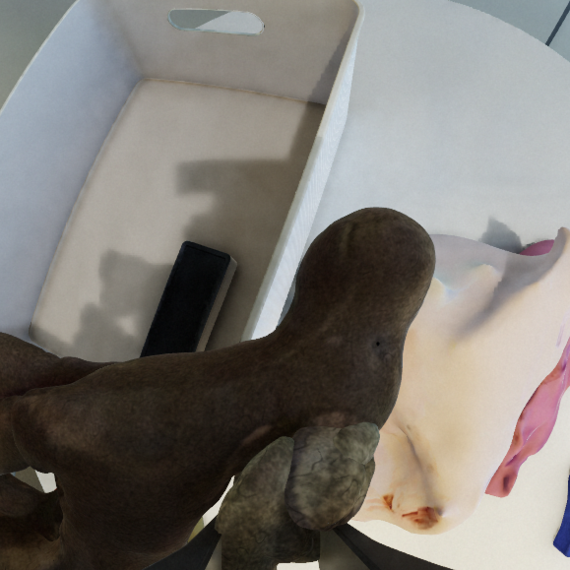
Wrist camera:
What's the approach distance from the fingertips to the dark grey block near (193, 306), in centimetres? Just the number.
23.6
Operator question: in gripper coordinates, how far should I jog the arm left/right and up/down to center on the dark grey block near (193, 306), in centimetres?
6.0 to the left, 3.7 down
